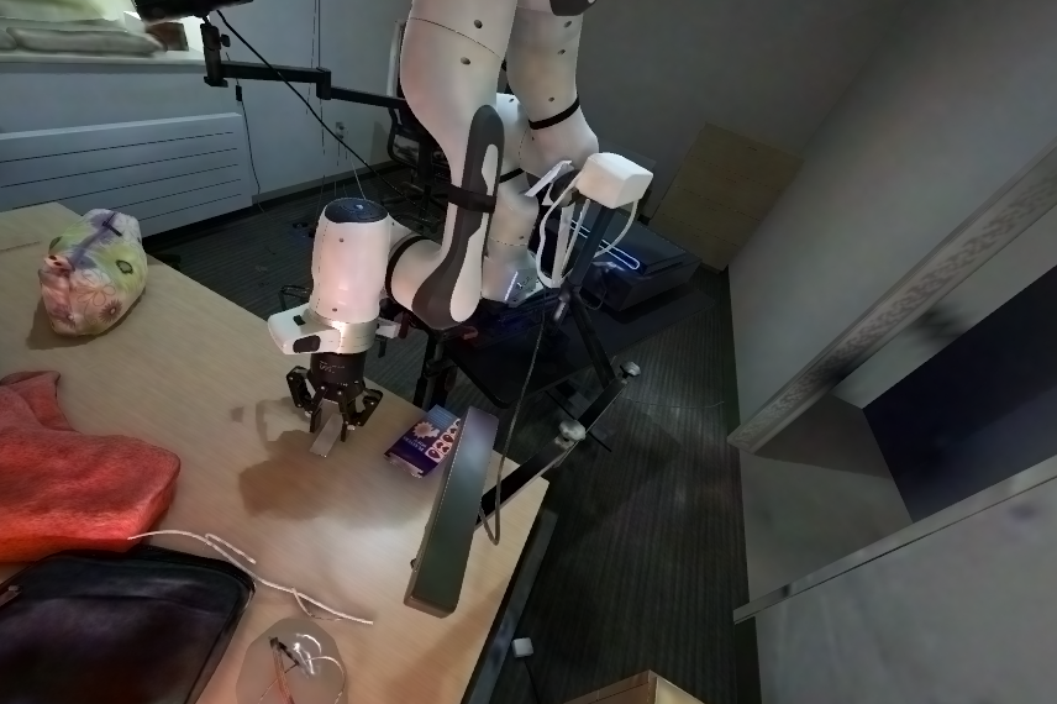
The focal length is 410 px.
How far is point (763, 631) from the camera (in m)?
1.276
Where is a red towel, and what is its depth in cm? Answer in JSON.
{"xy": [52, 495], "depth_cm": 44.8}
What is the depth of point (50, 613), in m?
0.383
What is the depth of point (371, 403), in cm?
59.3
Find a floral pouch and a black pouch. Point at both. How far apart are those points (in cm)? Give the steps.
Floral pouch: pixel (87, 253), depth ≈ 65.6 cm
Black pouch: pixel (10, 647), depth ≈ 36.1 cm
Difference across the image ≈ 48.5 cm
Depth difference = 65.6 − 36.1 = 29.5 cm
Distance = √(difference across the image² + depth difference²) = √(48.5² + 29.5²) = 56.8 cm
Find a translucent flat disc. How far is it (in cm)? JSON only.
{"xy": [306, 673], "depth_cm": 43.6}
